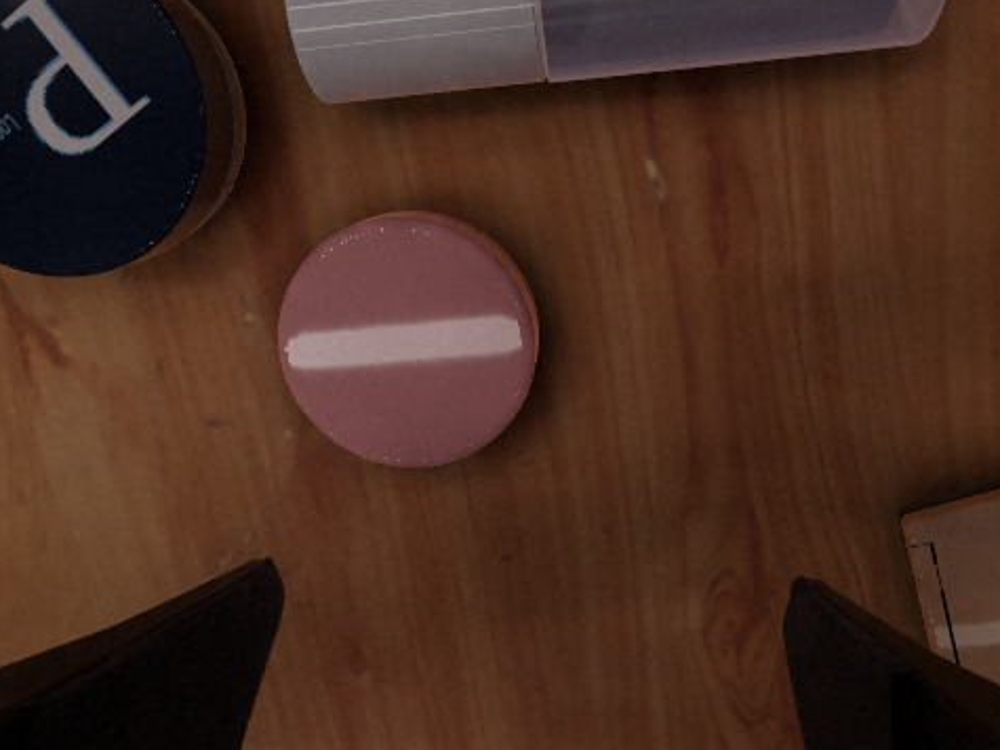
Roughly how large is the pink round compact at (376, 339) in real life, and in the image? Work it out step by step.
Physical size: about 5.5 cm
Edges: (277, 339), (538, 339)
Size in pixels = 538 - 277 = 261 px
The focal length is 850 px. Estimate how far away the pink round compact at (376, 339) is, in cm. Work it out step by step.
Distance from the camera = focal length * physical size / size in pixels = 850 * 5.5 / 261 = 17.9 cm
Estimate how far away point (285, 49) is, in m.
0.181
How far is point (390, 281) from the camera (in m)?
0.176
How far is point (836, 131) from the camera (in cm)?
18.3
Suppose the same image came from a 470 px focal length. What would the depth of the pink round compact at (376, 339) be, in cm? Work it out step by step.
Distance from the camera = focal length * physical size / size in pixels = 470 * 5.5 / 261 = 9.9 cm
